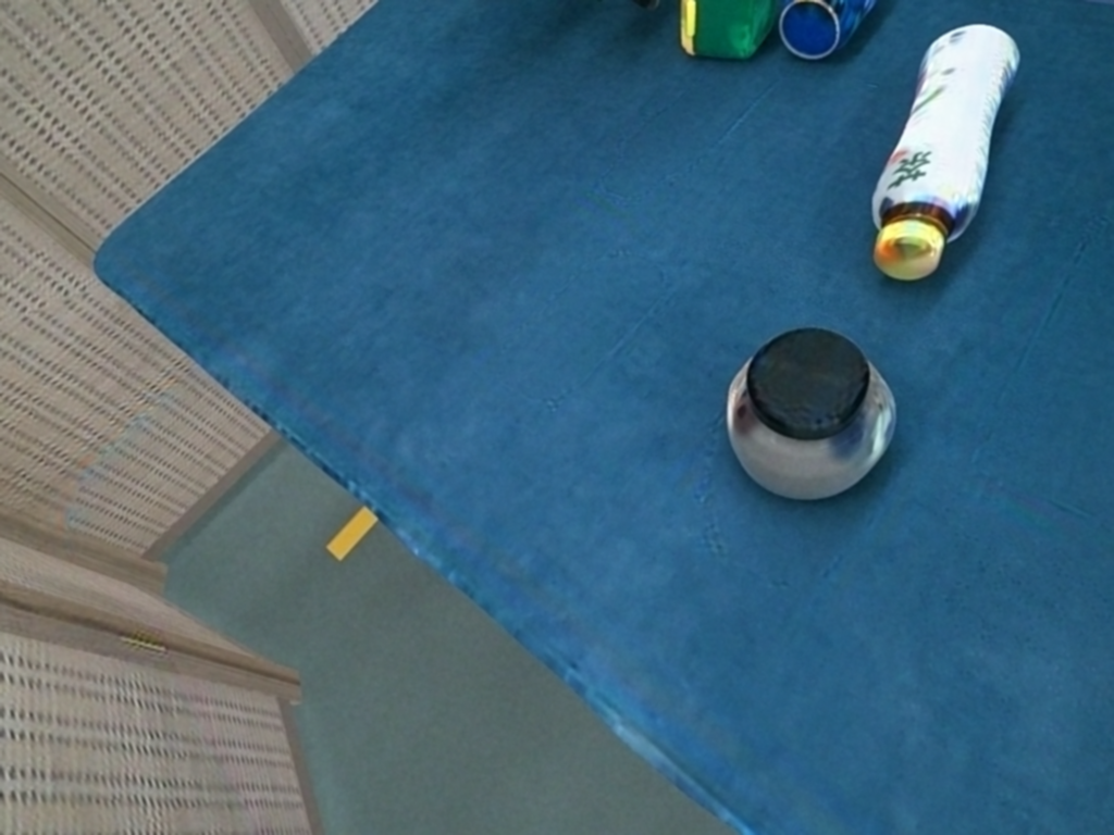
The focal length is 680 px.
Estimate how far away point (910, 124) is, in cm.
50.2
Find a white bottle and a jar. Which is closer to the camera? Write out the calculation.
White bottle: at (967, 75), depth ≈ 49.1 cm
Jar: at (869, 441), depth ≈ 38.4 cm
Compare the depths: 38.4 < 49.1
Closer: jar
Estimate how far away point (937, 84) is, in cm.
50.1
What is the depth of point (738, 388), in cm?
41.1
